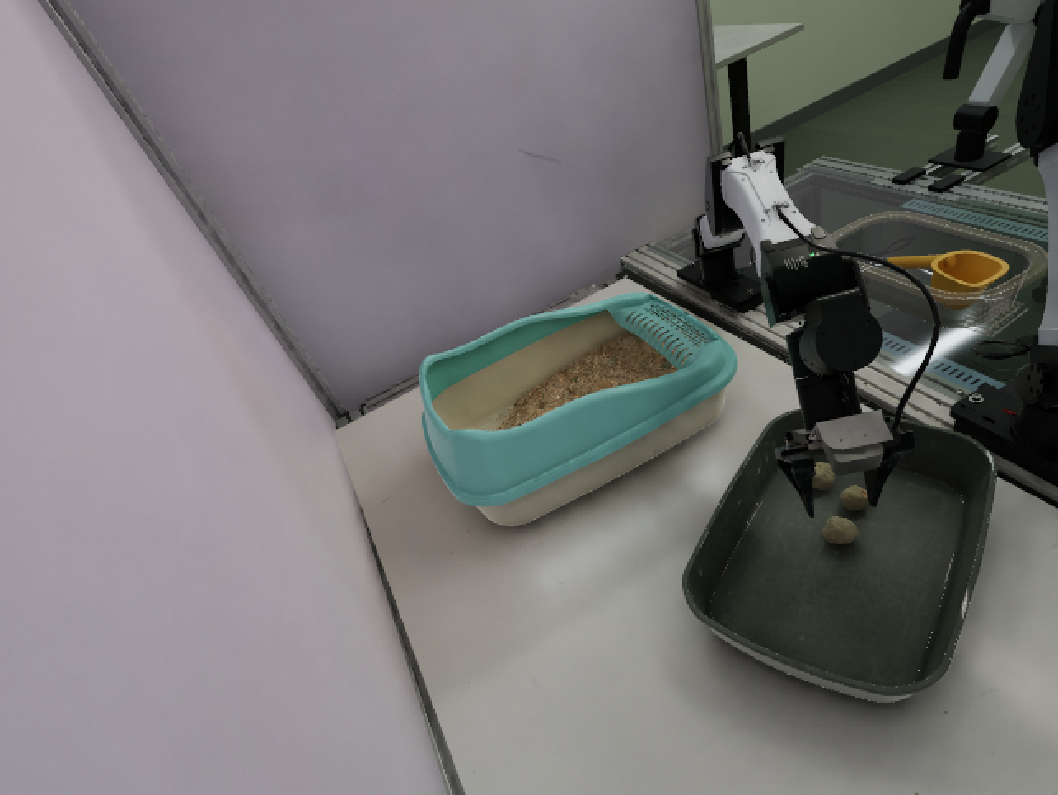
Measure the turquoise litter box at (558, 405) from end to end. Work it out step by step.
Physical size: about 45.4 cm
Edge pixels: (432, 457), (723, 339)
Size in the image = sqrt((723 - 432)^2 + (457 - 339)^2) = 314 px
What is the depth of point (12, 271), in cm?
36.4
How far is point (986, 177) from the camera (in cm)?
125.1
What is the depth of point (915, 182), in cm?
127.9
